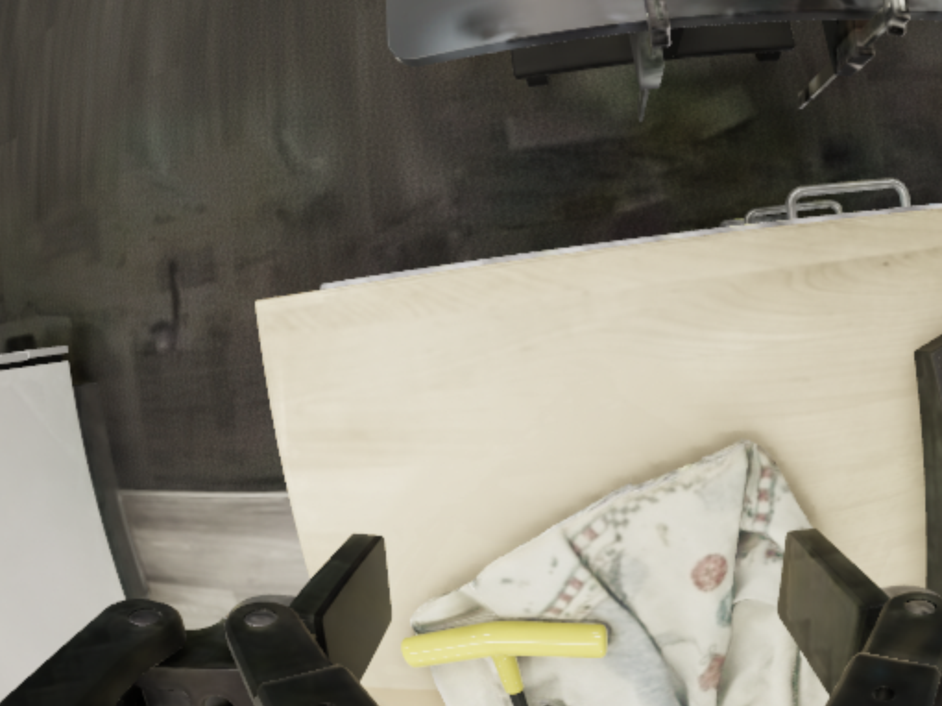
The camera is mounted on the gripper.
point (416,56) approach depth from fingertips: 32.4 cm
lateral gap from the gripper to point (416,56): Left 12.1 cm
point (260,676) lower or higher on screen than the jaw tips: Lower
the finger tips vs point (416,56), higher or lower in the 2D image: Lower
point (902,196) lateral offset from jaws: Right 26.6 cm
